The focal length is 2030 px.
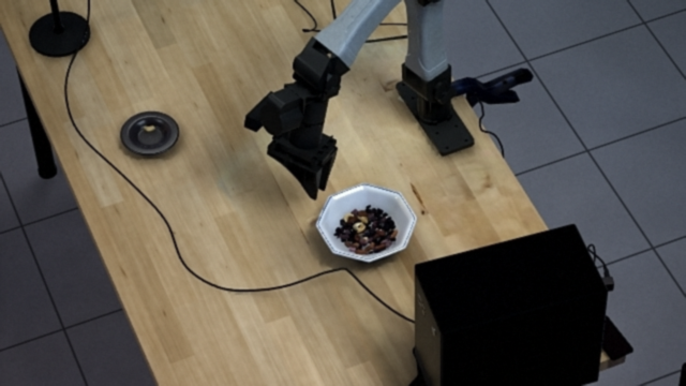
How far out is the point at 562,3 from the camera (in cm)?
505.5

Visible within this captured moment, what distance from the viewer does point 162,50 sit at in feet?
12.901

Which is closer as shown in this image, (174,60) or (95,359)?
(174,60)

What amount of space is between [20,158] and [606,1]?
1494 millimetres

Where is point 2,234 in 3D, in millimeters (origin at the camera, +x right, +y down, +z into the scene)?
(-775, 94, 4621)

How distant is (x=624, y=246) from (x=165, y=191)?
4.204ft

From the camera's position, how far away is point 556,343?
3266mm

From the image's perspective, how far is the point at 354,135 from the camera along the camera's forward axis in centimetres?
377.3

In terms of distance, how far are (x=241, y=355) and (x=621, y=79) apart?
1745mm

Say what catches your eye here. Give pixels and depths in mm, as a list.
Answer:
- black plate (155,137): 3775 mm
- white bowl (330,214): 3598 mm
- computer (460,317): 3174 mm

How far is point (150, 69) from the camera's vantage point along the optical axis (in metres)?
3.901

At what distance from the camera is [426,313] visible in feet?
10.640

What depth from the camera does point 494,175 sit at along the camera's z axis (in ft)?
12.135

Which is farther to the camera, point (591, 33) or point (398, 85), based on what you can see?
point (591, 33)

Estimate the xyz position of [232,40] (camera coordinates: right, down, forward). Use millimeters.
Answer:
(-216, -297, 3946)

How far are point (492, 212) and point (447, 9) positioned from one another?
149.8 cm

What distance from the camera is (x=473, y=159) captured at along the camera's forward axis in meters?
3.726

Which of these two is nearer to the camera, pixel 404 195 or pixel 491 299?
pixel 491 299
